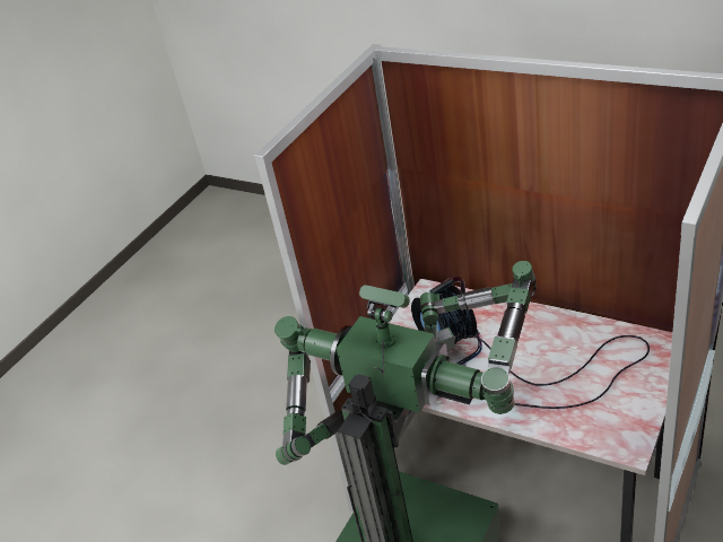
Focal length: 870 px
Is the spot at pixel (480, 508) nearer to the camera than the spot at pixel (202, 440), or the other way round?
(A) the spot at pixel (202, 440)
(B) the spot at pixel (480, 508)
=> (B)
Next, the distance between the spot at pixel (329, 384) and the spot at pixel (629, 167).
(A) 2.3 metres
(B) 1.3 metres
=> (B)
What depth does the camera see the spot at pixel (329, 384) at?
(A) 0.9 metres
(B) 1.4 metres
(C) 3.3 metres
(D) 2.2 metres
=> (C)
What distance separates the spot at pixel (398, 272) from the camera?
(A) 7.1 metres
(B) 3.7 metres
(C) 1.9 metres
(D) 1.0 metres
=> (B)
Tell me the distance from the camera to the spot at pixel (289, 211).
(A) 2.8 metres
(B) 1.3 metres
=> (A)
